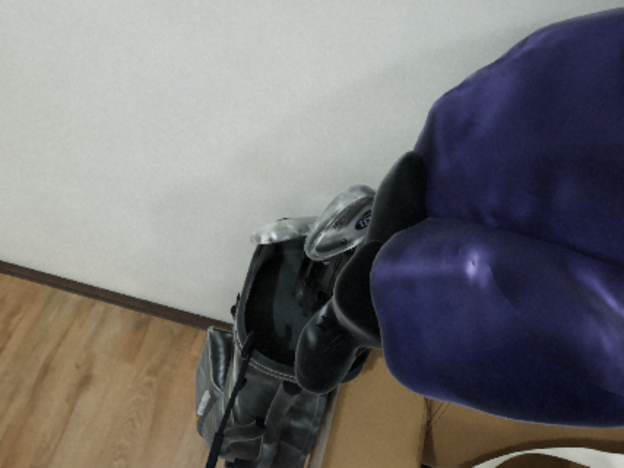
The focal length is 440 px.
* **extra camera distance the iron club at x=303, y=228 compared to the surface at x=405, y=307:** 13.4 cm
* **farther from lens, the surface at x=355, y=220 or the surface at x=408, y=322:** the surface at x=355, y=220
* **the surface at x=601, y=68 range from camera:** 23.9 cm
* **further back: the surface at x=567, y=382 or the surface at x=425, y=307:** the surface at x=425, y=307
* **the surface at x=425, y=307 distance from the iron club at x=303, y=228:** 17.2 cm
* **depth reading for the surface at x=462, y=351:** 22.2 cm
